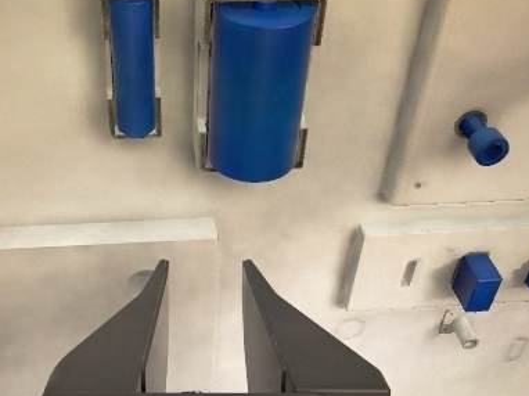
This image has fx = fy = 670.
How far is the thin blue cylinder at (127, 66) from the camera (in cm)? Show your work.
Real span: about 1.4 cm
Edge pixels: (113, 67), (153, 65)
Span in the image = sqrt((153 - 113)^2 + (67 - 65)^2) = 40 px
Depth = focal length * real span / span in the image = 670 * 1.4 / 40 = 23.4 cm
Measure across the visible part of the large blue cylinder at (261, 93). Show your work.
Real span: about 6.1 cm
Edge pixels: (258, 182), (265, 1)
Span in the image = sqrt((265 - 258)^2 + (182 - 1)^2) = 181 px
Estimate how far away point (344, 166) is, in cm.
27.8
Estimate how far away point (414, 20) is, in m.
0.238
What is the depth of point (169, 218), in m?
0.288
